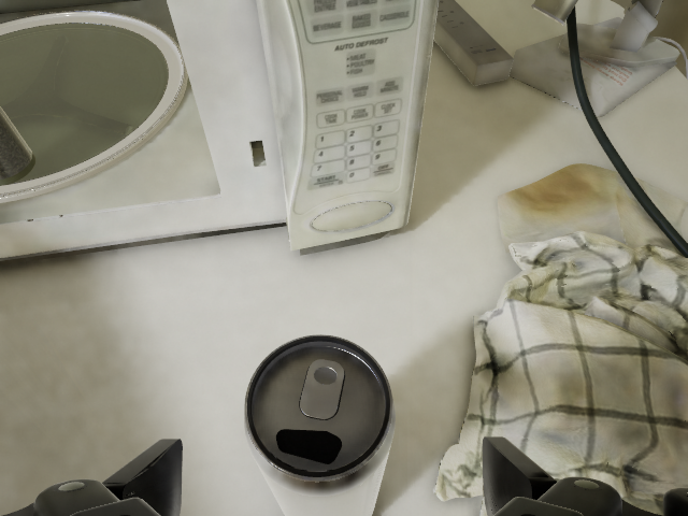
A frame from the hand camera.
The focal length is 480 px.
Q: depth of the power strip near x=478, y=56
A: The depth is 54.2 centimeters.
Q: The power cable near x=636, y=189 is how far from the camera?
A: Looks like 42.3 centimeters.
Q: What depth would a depth sensor at the camera report for pixel x=18, y=202?
A: 37.7 centimeters, roughly.
Q: What's the depth to the tall can near x=304, y=419?
A: It's about 17.5 centimeters away.
Q: Please report the distance between the lens and pixel x=433, y=295.
A: Maybe 38.2 centimeters.
Q: At what distance from the camera does pixel x=49, y=211 appear?
A: Its depth is about 36.8 centimeters.
Q: distance from camera to pixel x=6, y=395?
A: Depth: 33.4 centimeters.
